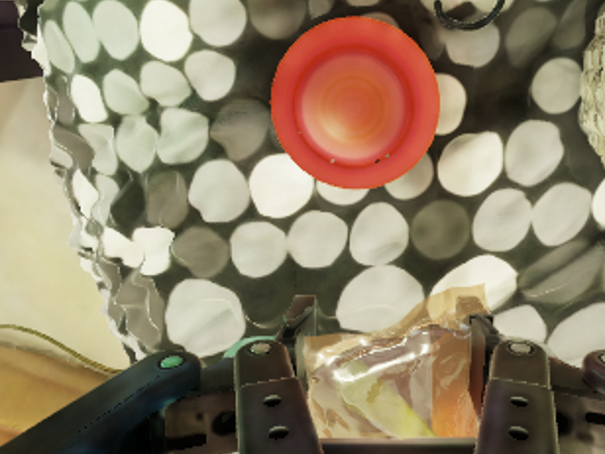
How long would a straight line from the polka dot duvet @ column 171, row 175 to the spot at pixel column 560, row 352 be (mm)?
Approx. 383 millimeters.
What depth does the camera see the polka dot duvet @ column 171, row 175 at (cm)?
Approx. 42.6 centimeters.
